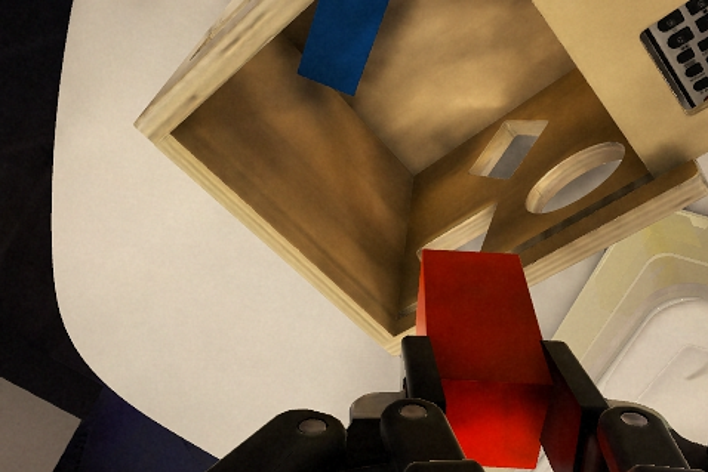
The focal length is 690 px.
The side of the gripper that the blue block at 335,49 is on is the left.
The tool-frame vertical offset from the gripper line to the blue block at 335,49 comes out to 3.0 in up.
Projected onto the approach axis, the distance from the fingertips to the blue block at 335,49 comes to 6.8 in.
